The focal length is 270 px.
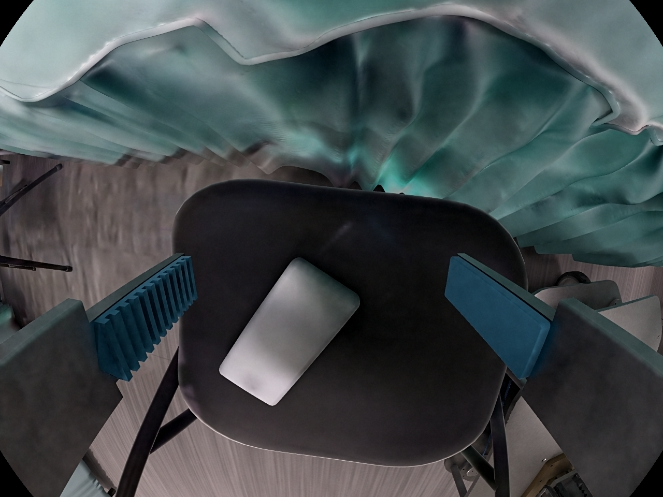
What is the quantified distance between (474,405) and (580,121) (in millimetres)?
329

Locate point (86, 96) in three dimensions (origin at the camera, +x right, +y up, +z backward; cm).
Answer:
(-26.1, 16.3, -16.5)

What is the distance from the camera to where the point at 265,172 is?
1.803 feet

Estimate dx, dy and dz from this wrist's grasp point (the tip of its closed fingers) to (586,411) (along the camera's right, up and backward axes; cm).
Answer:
(5.2, -2.1, 6.2)

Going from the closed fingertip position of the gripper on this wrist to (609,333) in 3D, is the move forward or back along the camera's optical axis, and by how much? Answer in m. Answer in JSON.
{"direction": "back", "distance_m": 0.063}

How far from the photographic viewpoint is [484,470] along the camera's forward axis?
24.7 centimetres

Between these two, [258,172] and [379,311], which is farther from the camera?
[258,172]

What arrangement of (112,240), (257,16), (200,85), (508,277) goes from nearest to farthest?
(257,16)
(200,85)
(508,277)
(112,240)

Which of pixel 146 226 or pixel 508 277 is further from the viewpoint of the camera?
pixel 146 226

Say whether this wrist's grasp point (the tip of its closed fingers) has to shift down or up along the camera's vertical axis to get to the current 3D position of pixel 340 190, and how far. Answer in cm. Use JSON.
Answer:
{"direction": "up", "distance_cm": 6.5}

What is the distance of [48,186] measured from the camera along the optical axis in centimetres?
68.7

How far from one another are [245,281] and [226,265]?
0.96 inches

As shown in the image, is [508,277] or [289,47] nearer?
[289,47]

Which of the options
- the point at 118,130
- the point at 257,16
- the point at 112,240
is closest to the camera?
the point at 257,16

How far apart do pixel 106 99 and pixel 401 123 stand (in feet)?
1.074

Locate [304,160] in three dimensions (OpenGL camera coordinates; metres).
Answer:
(-0.052, 0.168, -0.490)

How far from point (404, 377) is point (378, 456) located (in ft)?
0.459

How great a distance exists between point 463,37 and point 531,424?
0.516 meters

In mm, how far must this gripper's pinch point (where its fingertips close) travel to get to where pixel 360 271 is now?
155

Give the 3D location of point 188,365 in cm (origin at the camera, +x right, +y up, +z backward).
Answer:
(-17.2, -14.0, -26.8)

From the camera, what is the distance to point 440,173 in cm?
37.1

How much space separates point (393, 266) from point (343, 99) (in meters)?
0.156

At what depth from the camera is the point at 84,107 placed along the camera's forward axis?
0.196 metres

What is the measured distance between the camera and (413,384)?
25.5 cm

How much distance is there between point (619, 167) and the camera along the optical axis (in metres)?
0.163

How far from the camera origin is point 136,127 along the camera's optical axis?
274 mm

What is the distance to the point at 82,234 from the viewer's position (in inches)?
27.63
